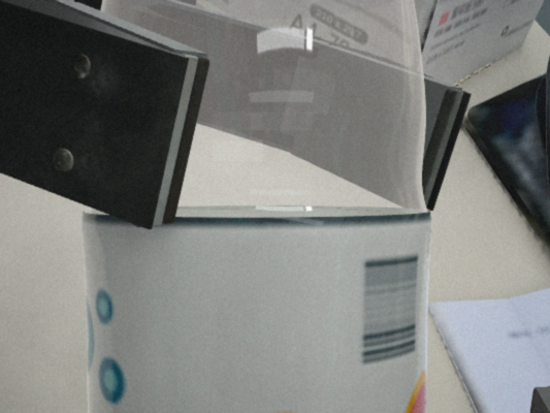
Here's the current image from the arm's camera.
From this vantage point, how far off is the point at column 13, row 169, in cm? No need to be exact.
~12 centimetres

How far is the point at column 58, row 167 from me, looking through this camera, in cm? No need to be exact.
~12 centimetres

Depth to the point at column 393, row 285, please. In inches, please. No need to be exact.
~5 inches

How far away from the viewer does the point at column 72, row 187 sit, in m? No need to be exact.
~0.12 metres

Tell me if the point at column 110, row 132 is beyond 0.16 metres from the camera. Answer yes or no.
no

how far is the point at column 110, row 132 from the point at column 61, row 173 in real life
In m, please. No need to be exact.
~0.01 metres

